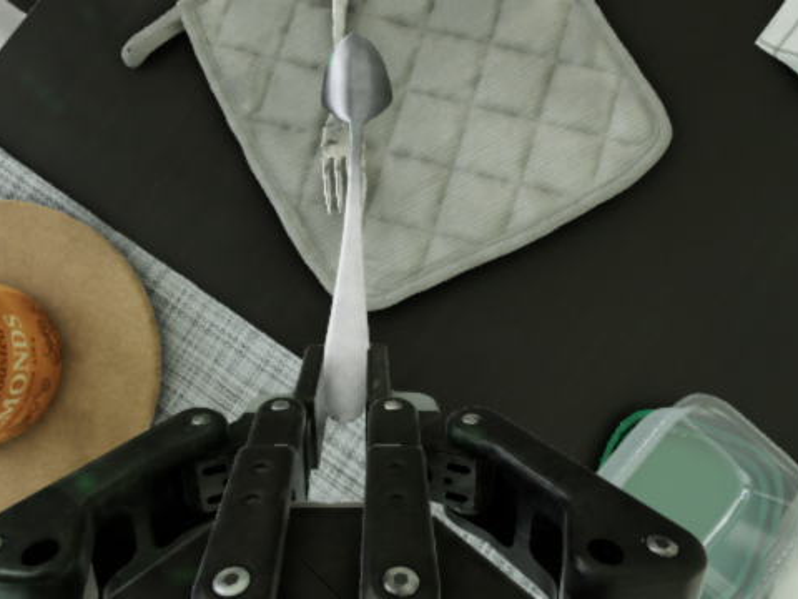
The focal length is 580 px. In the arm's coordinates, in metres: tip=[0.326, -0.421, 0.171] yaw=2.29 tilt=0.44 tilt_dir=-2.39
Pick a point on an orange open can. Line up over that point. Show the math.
Orange open can: pixel (10, 343)
Going straight down, the gripper lands at: (359, 365)
Gap right in the image ≈ -0.157 m
Gap up in the image ≈ 0.011 m
Image right, in the arm's axes = (cos(yaw), sin(yaw)) = (cos(2.29), sin(2.29)) = (-0.659, 0.752)
Image up, in the arm's axes = (-sin(yaw), cos(yaw)) = (-0.752, -0.659)
Move = gap right · image right + gap up · image up = -0.157 · (-0.659, 0.752) + 0.011 · (-0.752, -0.659) = (0.095, -0.125) m
Goal = tip + move = (0.326, -0.421) + (0.095, -0.125) = (0.421, -0.546) m
Length of the move = √(0.095² + (-0.125)²) = 0.157 m
Lined up before the move (within 0.02 m)? 0.157 ≥ 0.02, so no
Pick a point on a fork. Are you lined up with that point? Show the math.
Fork: pixel (341, 130)
Going straight down, the gripper lands at: (359, 365)
Gap right in the image ≈ -0.008 m
Gap up in the image ≈ 0.126 m
Image right, in the arm's axes = (cos(yaw), sin(yaw)) = (cos(2.29), sin(2.29)) = (-0.659, 0.752)
Image up, in the arm's axes = (-sin(yaw), cos(yaw)) = (-0.752, -0.659)
Move = gap right · image right + gap up · image up = -0.008 · (-0.659, 0.752) + 0.126 · (-0.752, -0.659) = (-0.089, -0.089) m
Goal = tip + move = (0.326, -0.421) + (-0.089, -0.089) = (0.237, -0.510) m
Length of the move = √((-0.089)² + (-0.089)²) = 0.126 m
Lined up (within 0.02 m)? 0.126 ≥ 0.02, so no
